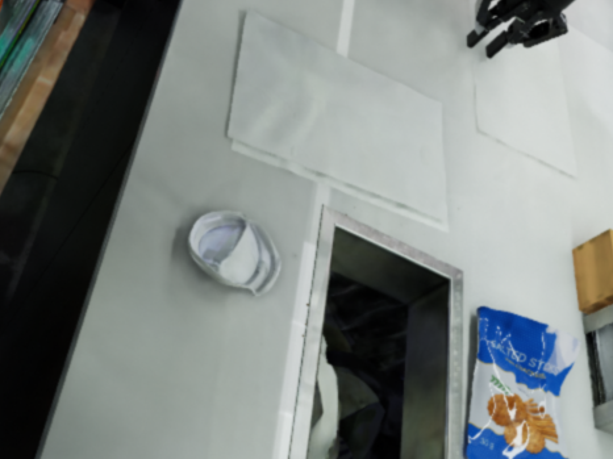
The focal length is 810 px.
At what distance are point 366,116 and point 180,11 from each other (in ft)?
0.800

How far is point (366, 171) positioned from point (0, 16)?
0.433 m

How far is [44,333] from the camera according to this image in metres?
0.859

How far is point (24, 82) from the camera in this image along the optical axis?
843mm

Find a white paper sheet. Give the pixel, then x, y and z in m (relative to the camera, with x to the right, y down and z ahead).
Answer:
(378, 147), at (0.082, -0.094, 0.931)

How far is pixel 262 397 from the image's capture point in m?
0.705

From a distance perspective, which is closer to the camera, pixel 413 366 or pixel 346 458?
pixel 413 366

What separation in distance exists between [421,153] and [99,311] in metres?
0.464

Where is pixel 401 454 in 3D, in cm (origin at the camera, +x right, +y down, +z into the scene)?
(9.9, 23.5, 85.0)

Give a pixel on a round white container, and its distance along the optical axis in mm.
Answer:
(241, 249), 745 mm

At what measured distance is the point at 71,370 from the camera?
2.049 ft

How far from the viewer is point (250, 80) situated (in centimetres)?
87.1

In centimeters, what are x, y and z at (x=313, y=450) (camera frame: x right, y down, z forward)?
(0.8, 23.8, 87.4)

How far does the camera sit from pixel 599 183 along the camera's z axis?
3.774 feet

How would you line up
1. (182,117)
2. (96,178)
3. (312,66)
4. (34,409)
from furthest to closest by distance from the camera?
(96,178)
(312,66)
(182,117)
(34,409)

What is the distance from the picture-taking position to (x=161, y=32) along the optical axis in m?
1.036

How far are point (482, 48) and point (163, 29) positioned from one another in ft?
1.470

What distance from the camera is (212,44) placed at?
2.857 feet

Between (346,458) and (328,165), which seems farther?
(346,458)

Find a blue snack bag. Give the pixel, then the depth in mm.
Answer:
[518, 351], 873 mm
